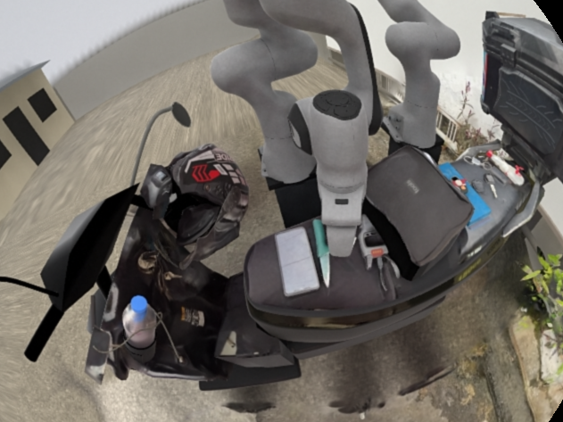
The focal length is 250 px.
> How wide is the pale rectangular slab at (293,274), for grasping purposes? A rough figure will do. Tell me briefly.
Close to 0.08 m.
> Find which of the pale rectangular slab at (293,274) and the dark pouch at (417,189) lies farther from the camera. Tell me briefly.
The pale rectangular slab is farther.
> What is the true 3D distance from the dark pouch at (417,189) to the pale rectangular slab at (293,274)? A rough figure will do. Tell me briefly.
Straight line: 0.31 m.
